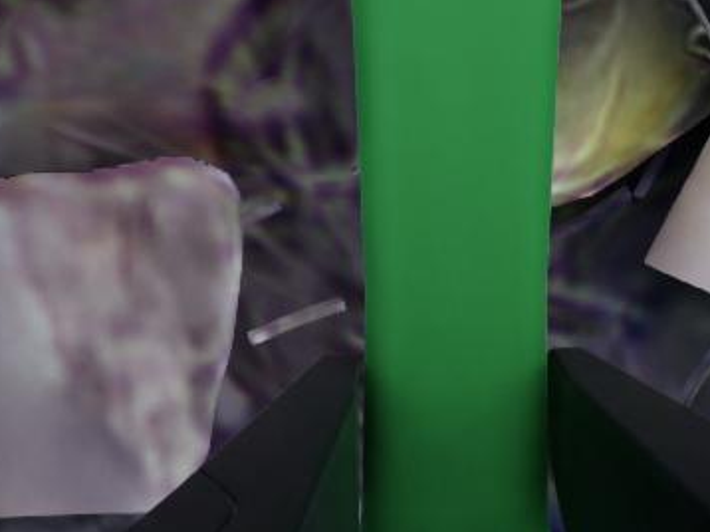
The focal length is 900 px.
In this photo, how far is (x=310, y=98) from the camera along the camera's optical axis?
11.06 inches

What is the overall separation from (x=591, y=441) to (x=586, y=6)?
0.187 metres

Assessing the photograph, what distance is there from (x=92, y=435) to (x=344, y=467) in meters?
0.183

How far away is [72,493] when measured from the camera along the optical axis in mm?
255

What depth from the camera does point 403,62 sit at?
3.88 inches

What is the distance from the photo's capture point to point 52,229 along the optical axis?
25.5cm

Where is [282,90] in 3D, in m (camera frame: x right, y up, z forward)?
(-0.022, 0.053, 0.280)

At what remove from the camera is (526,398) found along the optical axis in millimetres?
103

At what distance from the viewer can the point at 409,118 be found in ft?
0.326

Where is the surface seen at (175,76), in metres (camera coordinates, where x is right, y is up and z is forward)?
(-0.053, 0.056, 0.275)

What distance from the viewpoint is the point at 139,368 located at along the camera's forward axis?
0.830 feet

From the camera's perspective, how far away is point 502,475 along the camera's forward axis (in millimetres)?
103

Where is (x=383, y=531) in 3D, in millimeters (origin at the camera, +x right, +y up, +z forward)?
(3, -31, 104)

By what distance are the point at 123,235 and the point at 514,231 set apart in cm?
17.6

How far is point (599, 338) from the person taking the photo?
27.4 cm
